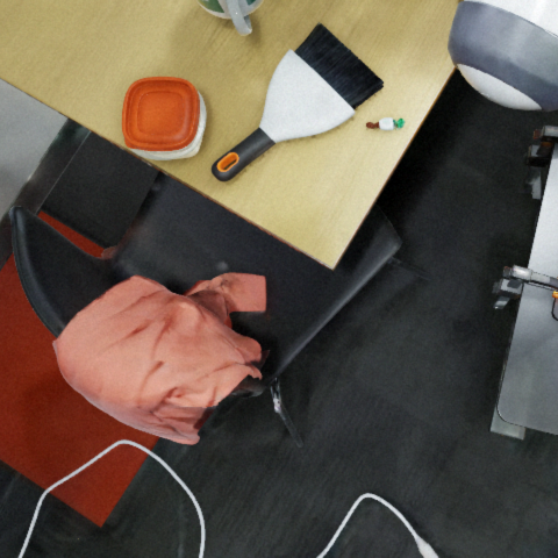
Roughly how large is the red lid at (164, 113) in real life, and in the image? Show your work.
True span ≈ 11.4 cm
Opposite edges: (122, 113), (199, 113)
Apparent span = 199 - 122 = 77 px
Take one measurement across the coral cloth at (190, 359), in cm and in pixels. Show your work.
True span ≈ 31.7 cm
Opposite edges: (57, 361), (266, 358)
Apparent span = √((266 - 57)² + (361 - 358)²) = 209 px
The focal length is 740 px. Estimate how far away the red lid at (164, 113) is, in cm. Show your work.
Depth = focal length · true span / apparent span = 740 · 11.4 / 77 = 109.6 cm
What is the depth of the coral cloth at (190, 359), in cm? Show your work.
Depth = focal length · true span / apparent span = 740 · 31.7 / 209 = 112.2 cm
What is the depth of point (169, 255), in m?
1.421
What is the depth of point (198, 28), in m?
1.200
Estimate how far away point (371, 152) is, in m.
1.143
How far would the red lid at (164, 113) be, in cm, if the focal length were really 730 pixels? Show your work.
Depth = focal length · true span / apparent span = 730 · 11.4 / 77 = 108.1 cm
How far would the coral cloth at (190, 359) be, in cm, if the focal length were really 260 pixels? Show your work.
Depth = focal length · true span / apparent span = 260 · 31.7 / 209 = 39.4 cm
